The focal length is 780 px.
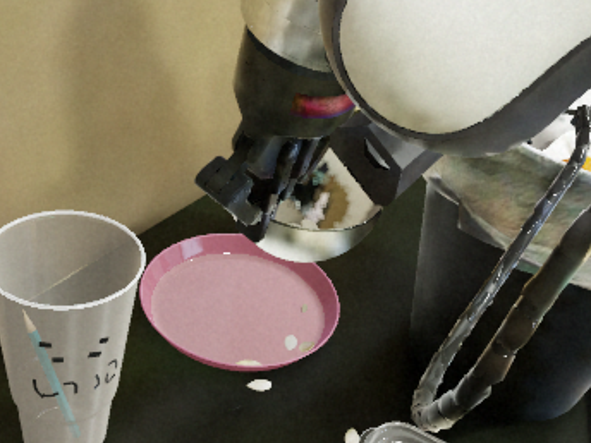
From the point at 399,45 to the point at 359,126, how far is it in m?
0.12

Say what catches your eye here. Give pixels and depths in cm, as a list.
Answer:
- pink plate [198,279]: 76.6 cm
- tall plastic cup [26,263]: 53.7 cm

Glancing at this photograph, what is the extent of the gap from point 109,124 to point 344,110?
31.9 cm

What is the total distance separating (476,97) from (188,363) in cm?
47.9

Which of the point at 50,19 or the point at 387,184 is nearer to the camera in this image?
the point at 387,184

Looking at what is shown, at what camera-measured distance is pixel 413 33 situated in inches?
9.79

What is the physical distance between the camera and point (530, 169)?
503 mm

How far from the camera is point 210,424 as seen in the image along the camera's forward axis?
627mm

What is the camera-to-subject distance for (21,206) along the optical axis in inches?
25.48

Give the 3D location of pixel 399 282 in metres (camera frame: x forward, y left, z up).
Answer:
(0.821, -0.110, -0.064)

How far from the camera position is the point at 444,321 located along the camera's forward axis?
25.98 inches

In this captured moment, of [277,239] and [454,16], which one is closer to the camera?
[454,16]

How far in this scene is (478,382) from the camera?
0.24 m

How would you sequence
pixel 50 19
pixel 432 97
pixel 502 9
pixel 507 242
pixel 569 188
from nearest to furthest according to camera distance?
1. pixel 502 9
2. pixel 432 97
3. pixel 569 188
4. pixel 507 242
5. pixel 50 19

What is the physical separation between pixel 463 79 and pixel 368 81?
0.04 metres

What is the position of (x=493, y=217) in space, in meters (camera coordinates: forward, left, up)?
(0.540, -0.138, 0.003)

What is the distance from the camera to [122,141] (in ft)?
2.37

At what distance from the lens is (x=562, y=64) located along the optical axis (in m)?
0.24
